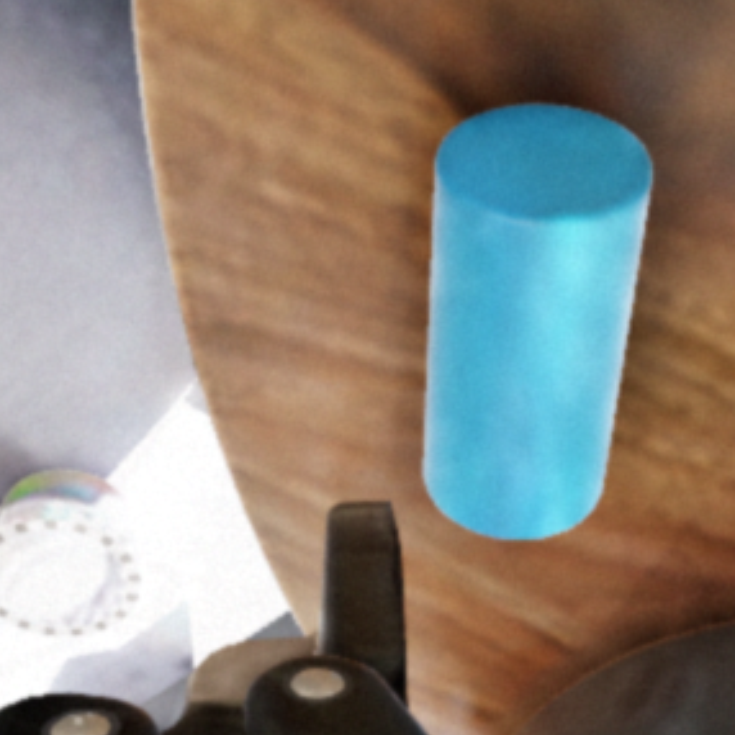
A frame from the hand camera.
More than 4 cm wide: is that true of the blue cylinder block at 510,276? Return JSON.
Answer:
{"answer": false}
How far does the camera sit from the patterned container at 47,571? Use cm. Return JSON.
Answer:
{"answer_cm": 130}
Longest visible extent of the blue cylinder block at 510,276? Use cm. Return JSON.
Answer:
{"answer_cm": 6}
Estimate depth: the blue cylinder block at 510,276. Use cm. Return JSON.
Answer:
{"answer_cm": 21}
